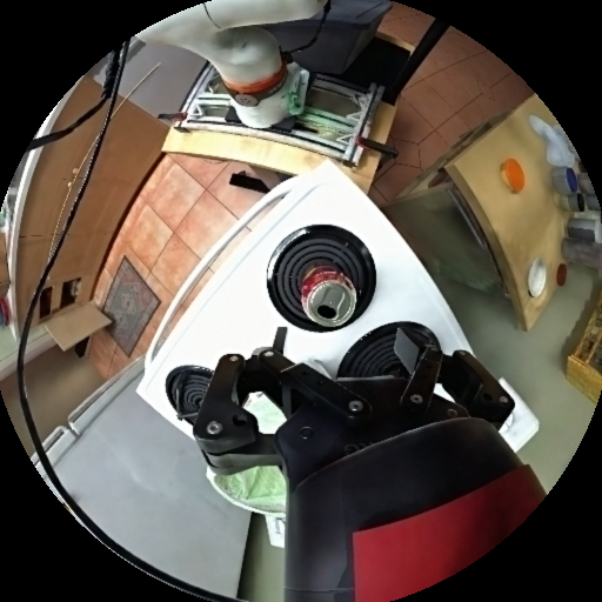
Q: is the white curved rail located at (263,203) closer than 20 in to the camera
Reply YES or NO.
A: YES
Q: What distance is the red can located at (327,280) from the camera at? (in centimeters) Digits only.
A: 23.6
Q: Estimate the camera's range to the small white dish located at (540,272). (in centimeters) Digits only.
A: 32.9
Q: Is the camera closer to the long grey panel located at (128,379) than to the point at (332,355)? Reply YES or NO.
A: NO
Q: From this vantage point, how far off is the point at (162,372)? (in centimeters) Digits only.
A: 44.2
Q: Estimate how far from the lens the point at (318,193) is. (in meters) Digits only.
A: 0.326
